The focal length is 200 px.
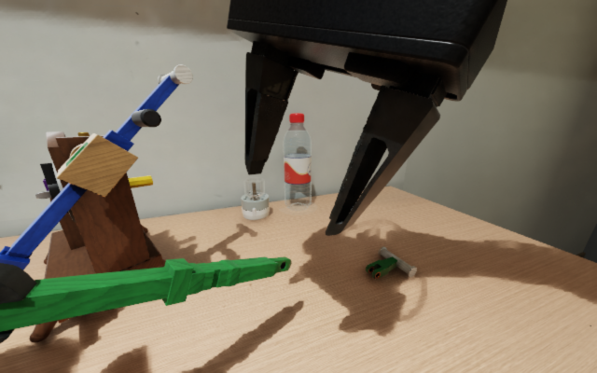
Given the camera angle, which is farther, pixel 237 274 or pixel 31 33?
pixel 31 33

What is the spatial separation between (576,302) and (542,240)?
1386mm

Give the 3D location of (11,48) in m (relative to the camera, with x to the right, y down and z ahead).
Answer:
(-0.435, -0.208, 0.302)

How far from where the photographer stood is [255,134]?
12.1 centimetres

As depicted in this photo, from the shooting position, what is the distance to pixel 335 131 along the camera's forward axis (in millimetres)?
514

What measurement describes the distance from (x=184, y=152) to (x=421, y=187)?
0.71 meters

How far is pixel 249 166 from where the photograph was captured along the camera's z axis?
0.13 m

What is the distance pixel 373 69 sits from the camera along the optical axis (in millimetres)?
62

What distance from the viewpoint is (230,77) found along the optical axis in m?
0.41

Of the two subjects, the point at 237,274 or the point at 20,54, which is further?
the point at 20,54

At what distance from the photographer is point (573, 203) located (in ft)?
3.62

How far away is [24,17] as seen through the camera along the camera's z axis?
0.977 ft

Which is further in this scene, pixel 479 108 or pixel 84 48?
pixel 479 108

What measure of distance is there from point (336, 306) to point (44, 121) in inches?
21.23

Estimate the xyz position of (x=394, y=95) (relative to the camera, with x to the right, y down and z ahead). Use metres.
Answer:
(0.032, -0.030, 0.066)

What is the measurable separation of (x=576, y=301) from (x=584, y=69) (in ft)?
3.83

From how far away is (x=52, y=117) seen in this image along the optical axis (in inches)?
13.28
